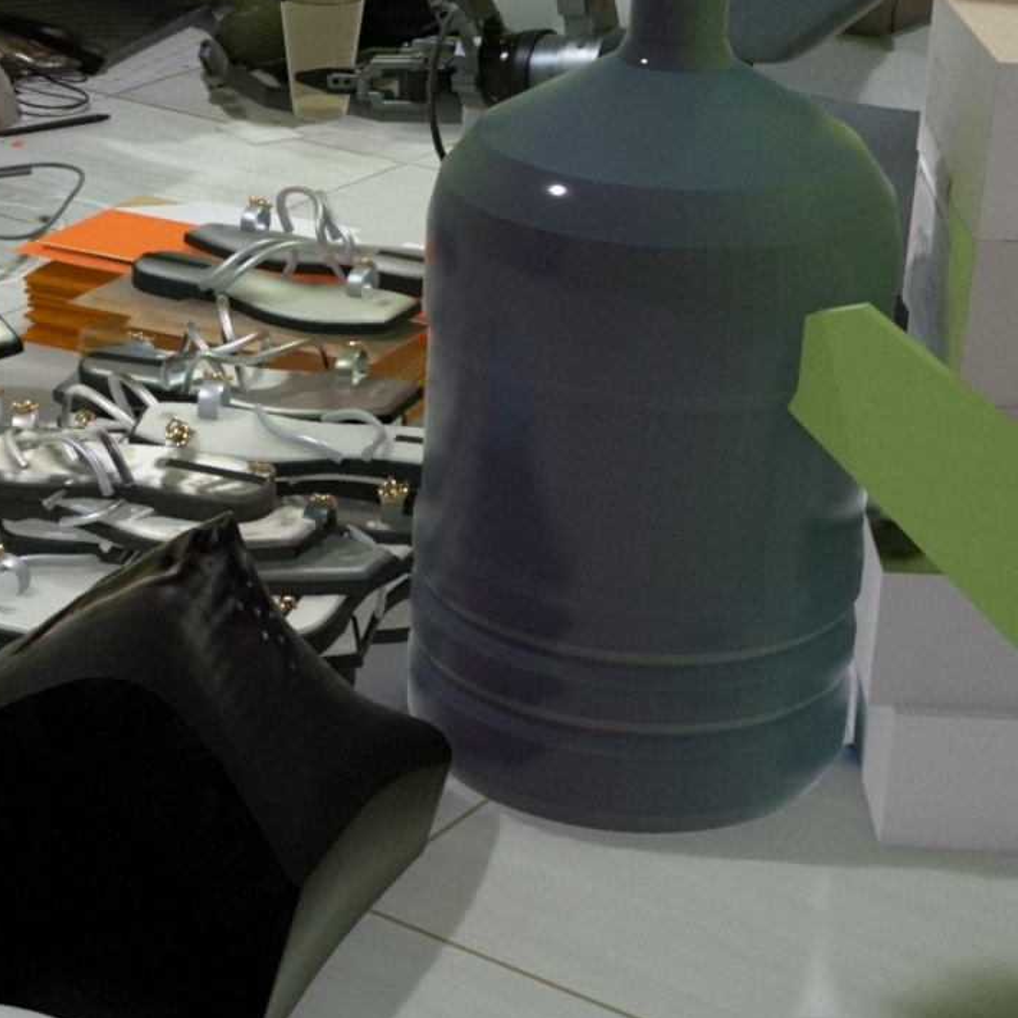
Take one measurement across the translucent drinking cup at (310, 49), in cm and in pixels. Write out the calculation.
Real span ≈ 5.3 cm
Edges: (285, 45), (355, 56)
Span in the image = √((355 − 285)² + (56 − 45)²) = 71 px
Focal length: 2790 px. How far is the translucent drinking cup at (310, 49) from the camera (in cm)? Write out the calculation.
Distance from the camera = focal length × real span / span in the image = 2790 × 5.3 / 71 = 208.3 cm
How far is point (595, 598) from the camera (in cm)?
155.5
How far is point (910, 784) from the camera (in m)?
1.603
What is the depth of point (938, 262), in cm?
160.3
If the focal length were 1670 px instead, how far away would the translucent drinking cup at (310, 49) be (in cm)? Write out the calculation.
Distance from the camera = focal length × real span / span in the image = 1670 × 5.3 / 71 = 124.7 cm
